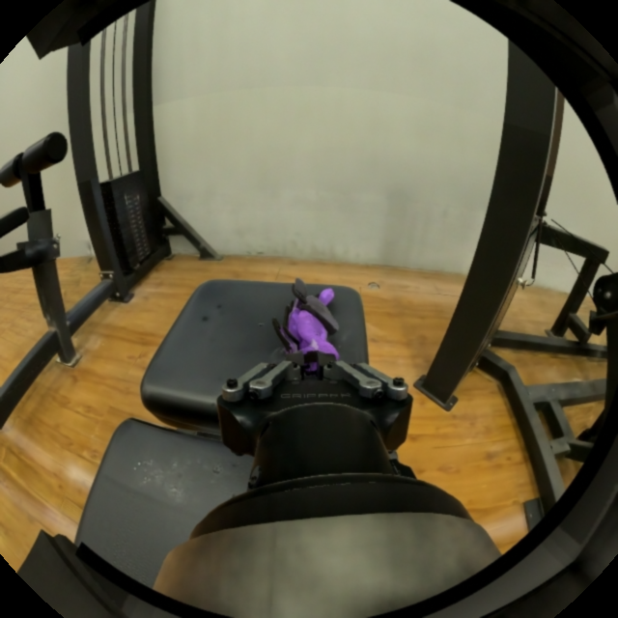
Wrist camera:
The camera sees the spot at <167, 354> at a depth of 26 centimeters.
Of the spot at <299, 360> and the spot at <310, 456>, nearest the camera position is the spot at <310, 456>.
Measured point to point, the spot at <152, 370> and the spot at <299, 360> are 17 centimeters apart.
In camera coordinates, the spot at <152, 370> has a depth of 24 centimeters.
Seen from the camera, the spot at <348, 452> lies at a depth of 6 centimeters.
